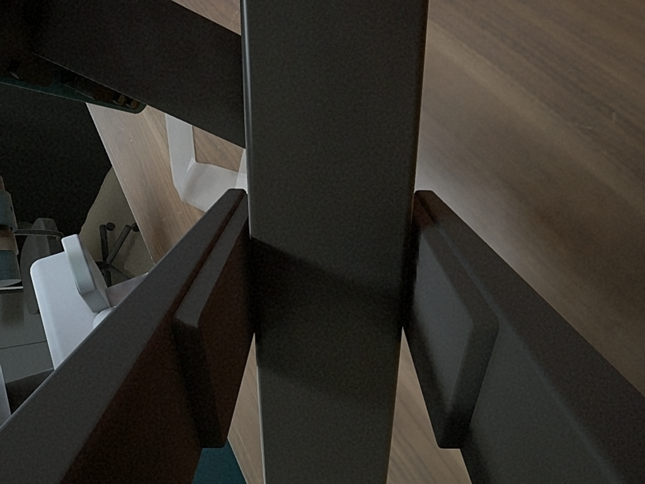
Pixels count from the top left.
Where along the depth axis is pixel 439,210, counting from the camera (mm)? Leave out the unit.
63

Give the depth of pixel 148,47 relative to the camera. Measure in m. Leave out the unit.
0.082

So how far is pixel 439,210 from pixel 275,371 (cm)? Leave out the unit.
4.2

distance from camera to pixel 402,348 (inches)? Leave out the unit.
10.1

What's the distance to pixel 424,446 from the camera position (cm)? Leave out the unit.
24.4

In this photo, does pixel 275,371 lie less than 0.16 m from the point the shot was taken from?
Yes.

